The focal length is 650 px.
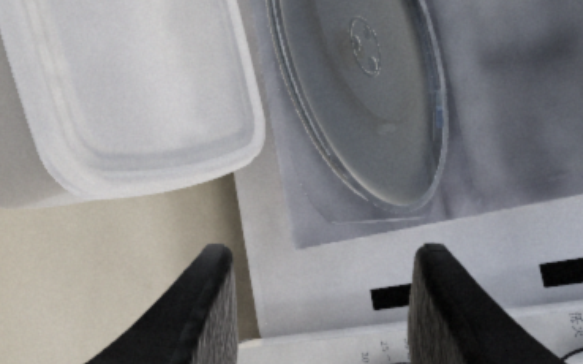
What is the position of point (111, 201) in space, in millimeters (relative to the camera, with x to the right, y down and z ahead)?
(-85, 9, 311)

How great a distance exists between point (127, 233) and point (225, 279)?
21.4 cm

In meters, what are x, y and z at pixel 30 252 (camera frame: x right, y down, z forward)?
(-0.106, 0.028, 0.268)

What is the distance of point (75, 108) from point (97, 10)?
4.2 centimetres

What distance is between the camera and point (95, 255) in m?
0.30

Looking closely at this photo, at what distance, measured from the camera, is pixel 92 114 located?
0.744ft

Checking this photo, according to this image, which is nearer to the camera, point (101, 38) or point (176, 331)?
point (176, 331)

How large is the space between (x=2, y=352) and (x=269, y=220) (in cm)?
14.4

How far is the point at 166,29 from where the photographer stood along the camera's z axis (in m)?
0.27

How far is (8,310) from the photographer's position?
0.25 m

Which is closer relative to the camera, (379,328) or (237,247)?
(379,328)

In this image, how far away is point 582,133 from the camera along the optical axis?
50.9cm

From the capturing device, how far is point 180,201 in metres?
0.35

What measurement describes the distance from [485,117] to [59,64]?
40.9cm

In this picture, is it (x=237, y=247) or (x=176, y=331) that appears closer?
(x=176, y=331)

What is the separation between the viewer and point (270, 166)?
0.35 metres

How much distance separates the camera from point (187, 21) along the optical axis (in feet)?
0.94
